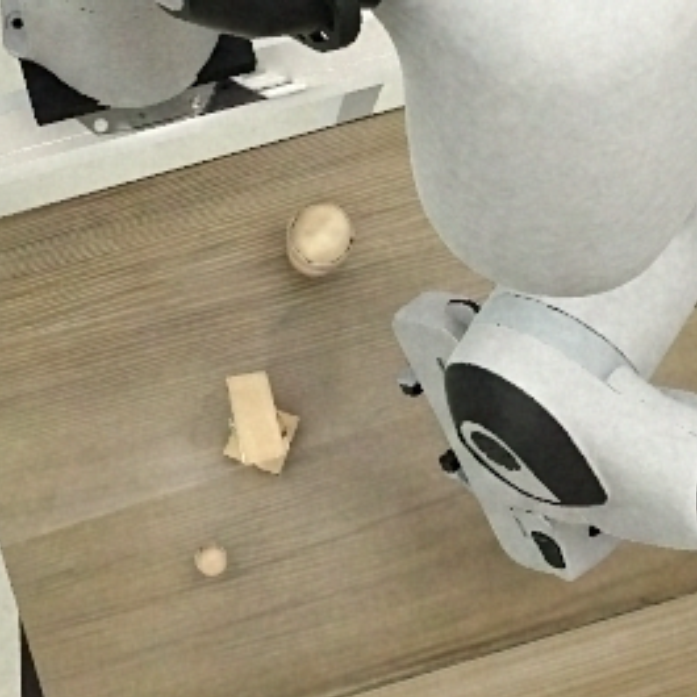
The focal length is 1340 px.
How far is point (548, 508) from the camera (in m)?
0.787
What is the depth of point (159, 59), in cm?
94.2
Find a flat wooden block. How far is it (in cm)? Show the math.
Position in the image: (256, 401)
Edge pixels: (245, 374), (264, 460)
Size in the image = sqrt((264 - 245)^2 + (460 - 374)^2) = 88 px
True size: about 6.1 cm
Depth = focal length * true size / size in the image = 1340 * 6.1 / 88 = 92.9 cm
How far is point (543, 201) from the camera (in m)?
0.432
